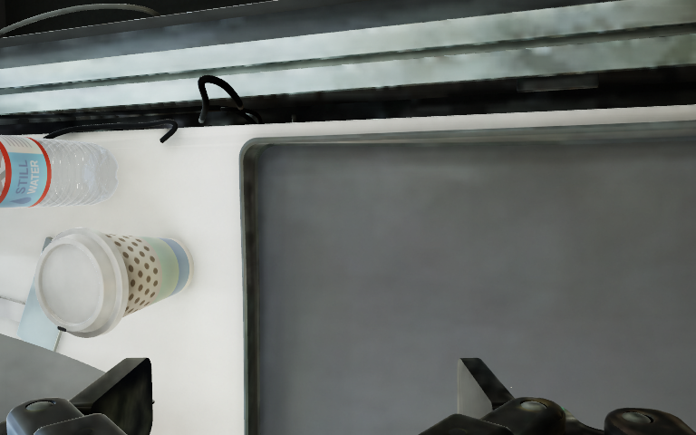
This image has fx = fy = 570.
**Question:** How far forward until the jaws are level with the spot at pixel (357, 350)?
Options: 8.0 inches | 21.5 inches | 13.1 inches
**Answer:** 13.1 inches

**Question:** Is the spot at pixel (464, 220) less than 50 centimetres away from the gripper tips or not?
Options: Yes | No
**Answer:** Yes

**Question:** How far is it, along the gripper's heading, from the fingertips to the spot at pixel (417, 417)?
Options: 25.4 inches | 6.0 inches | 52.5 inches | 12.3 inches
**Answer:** 12.3 inches

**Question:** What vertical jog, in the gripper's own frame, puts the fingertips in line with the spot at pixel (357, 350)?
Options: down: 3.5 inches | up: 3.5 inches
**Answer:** down: 3.5 inches

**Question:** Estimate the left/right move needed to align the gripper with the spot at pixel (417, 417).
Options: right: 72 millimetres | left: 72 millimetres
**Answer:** right: 72 millimetres

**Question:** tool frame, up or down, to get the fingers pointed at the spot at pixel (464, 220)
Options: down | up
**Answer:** up

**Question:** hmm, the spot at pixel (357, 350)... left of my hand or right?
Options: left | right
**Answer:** right

